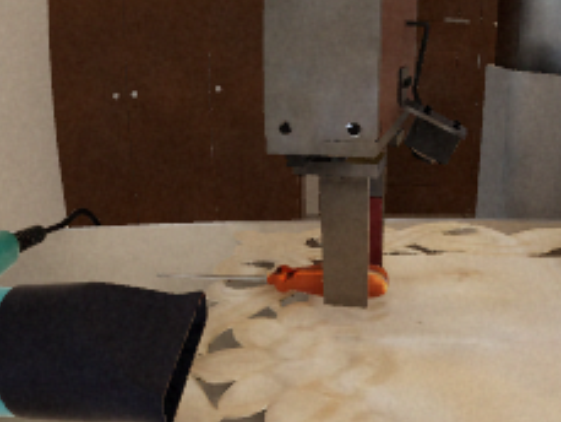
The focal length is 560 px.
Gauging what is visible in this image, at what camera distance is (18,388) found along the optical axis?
169 millimetres

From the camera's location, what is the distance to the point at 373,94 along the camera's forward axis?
201 millimetres

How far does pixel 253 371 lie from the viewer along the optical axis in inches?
9.65

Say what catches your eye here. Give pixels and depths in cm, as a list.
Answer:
- orange handled screwdriver (285, 273): 31.8 cm

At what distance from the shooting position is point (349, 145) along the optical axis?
0.209m

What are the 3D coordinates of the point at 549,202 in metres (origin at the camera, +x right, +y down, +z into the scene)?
(0.297, -0.014, 0.576)

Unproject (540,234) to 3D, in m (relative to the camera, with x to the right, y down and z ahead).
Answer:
(0.201, 0.016, 0.407)

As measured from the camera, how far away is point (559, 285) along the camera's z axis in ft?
1.039

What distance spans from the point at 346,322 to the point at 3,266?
23.4 cm

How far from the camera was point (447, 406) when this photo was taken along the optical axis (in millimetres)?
214

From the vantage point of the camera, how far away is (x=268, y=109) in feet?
0.705

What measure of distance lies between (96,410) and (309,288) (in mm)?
165

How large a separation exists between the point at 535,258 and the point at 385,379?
18.6 centimetres

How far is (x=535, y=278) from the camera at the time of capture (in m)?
0.328

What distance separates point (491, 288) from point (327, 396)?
0.143m
